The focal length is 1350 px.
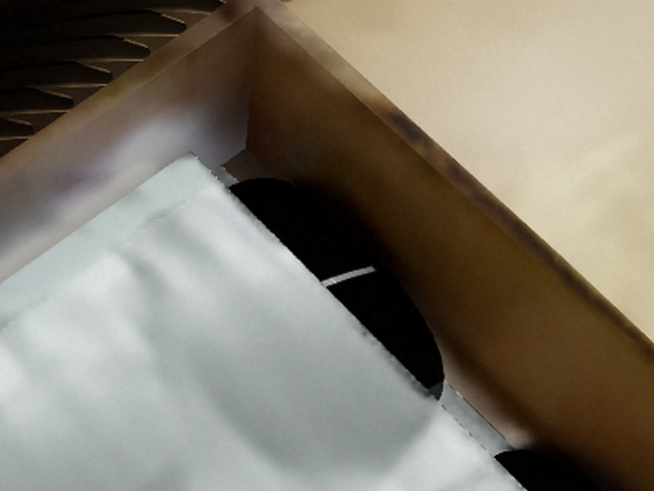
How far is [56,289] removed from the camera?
245 mm

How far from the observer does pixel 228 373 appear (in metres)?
0.241

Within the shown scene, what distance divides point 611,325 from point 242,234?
2.89 inches

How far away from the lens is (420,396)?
9.54 inches

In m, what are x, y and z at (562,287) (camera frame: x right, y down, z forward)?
(0.039, 0.007, 0.221)

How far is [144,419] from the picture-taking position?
0.235m

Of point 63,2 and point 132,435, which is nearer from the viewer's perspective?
point 132,435

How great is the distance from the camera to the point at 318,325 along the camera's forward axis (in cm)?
24.7

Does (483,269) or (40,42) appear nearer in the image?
(483,269)

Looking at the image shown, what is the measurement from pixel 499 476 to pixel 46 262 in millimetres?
90

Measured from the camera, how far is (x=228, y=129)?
0.266 metres

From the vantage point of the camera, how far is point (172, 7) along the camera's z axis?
0.935 feet

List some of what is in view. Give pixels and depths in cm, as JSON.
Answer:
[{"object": "brown cardboard tray box", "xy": [205, 99], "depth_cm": 25.1}]

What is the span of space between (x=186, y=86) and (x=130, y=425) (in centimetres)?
6.0

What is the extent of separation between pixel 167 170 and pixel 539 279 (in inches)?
3.01

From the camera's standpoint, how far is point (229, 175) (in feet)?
0.897

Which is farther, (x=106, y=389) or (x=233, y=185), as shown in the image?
(x=233, y=185)

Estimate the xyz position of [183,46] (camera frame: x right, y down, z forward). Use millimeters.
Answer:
(-24, -34, 236)
